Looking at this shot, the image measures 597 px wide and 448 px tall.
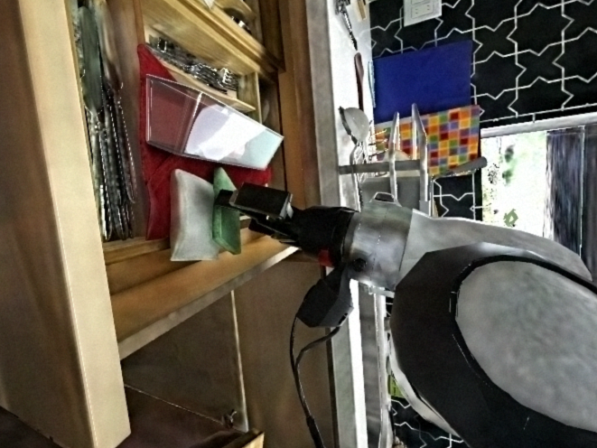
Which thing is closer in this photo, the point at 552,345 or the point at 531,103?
the point at 552,345

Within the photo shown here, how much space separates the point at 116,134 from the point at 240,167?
187 mm

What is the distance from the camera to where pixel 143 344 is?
198mm

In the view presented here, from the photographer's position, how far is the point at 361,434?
20.42 inches

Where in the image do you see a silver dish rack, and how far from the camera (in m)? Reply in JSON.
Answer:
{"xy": [359, 168], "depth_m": 0.398}

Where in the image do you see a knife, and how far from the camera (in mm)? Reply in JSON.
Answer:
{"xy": [89, 82], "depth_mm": 233}

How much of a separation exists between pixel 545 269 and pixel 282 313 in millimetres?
450

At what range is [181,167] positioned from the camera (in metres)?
0.30

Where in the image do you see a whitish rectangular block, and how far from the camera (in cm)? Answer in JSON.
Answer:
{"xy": [194, 231], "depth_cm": 27.9}

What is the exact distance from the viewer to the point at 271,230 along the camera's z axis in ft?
1.23

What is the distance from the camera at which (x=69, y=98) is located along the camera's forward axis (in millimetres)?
118

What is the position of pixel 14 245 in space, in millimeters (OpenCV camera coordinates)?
(-154, 11, 132)

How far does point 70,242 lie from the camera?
11.9 cm

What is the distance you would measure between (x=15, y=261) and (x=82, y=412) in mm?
88

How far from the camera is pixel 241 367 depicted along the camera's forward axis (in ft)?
1.92

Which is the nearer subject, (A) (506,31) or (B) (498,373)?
(B) (498,373)

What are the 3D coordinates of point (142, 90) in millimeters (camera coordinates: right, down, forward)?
(-159, -135, 245)

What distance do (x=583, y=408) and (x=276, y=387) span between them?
0.55m

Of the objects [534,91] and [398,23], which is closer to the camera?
[534,91]

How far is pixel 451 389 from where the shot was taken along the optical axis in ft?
0.38

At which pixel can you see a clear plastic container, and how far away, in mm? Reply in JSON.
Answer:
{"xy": [180, 110], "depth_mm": 223}
